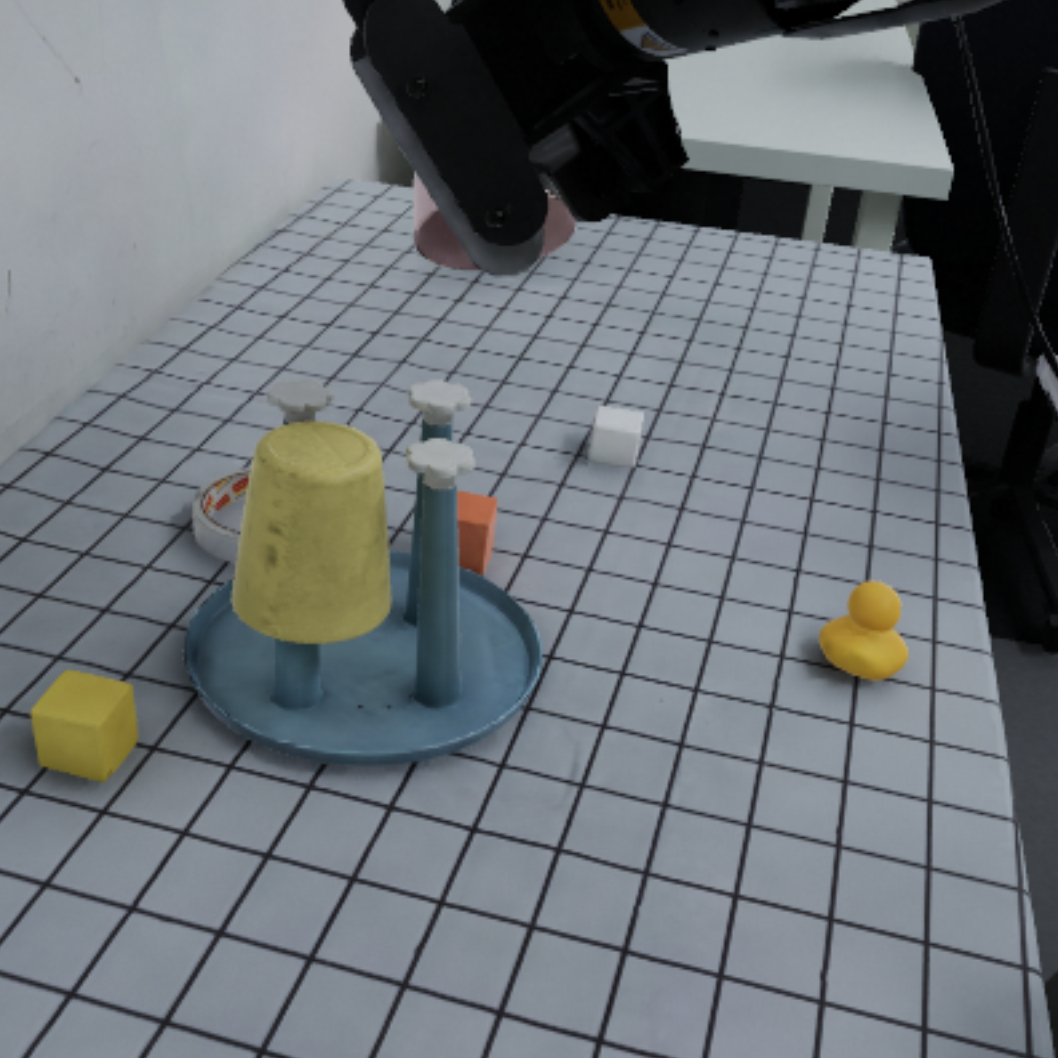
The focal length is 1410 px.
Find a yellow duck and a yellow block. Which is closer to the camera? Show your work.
Yellow duck: at (869, 634), depth: about 74.2 cm
Yellow block: at (70, 712), depth: about 62.5 cm
Comparison: 62.5 < 74.2
Closer: yellow block
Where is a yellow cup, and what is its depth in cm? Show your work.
Pixel: (337, 554)
Edges: (311, 422), (311, 643)
Size in the image = 643 - 422 = 221 px
Actual size: about 10.1 cm
Distance = focal length * actual size / size in the image = 1410 * 10.1 / 221 = 64.4 cm
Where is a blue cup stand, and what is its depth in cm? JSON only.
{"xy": [418, 674], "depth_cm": 69.4}
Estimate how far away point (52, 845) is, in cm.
60.1
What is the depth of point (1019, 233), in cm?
180.3
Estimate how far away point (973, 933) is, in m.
0.59
